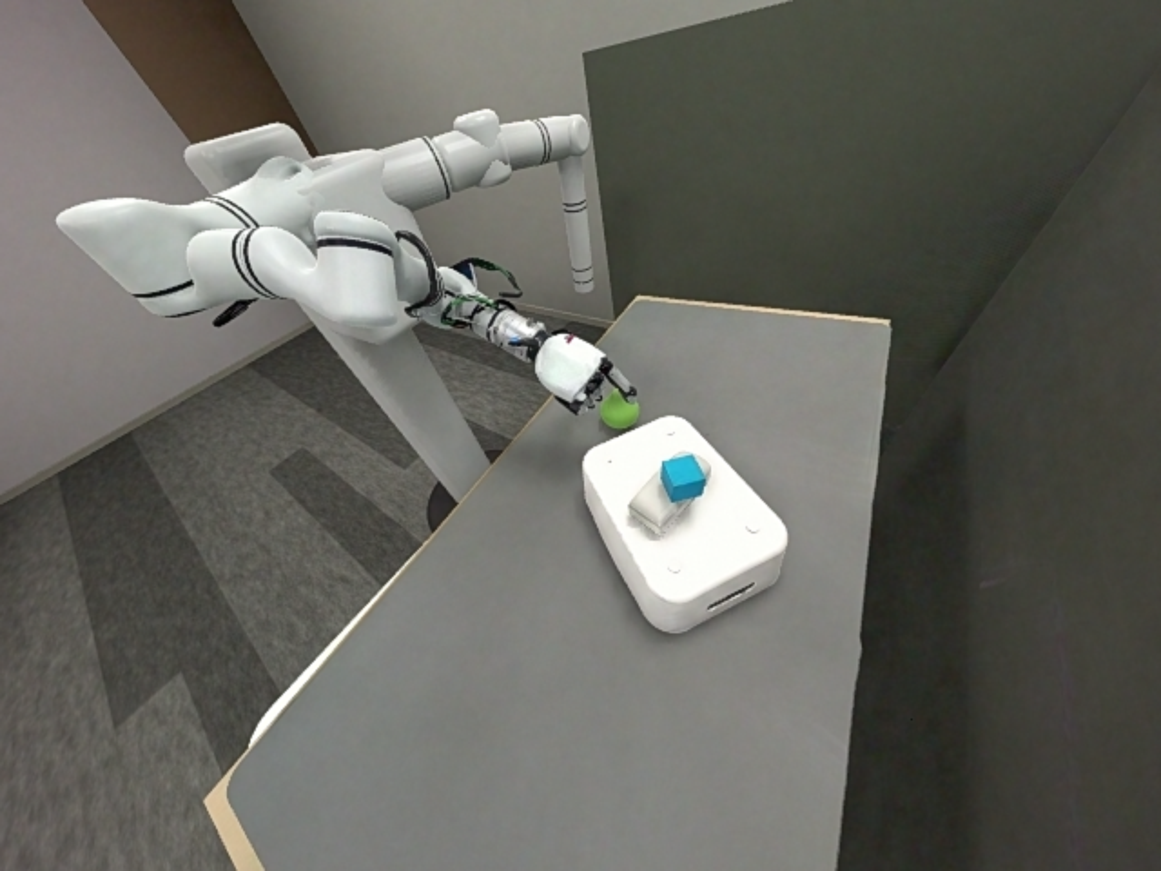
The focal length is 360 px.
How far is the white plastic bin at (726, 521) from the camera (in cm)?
48.7
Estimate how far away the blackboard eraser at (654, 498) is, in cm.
43.0
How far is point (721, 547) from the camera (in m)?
0.426
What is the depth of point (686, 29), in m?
0.873
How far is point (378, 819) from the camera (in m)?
0.388
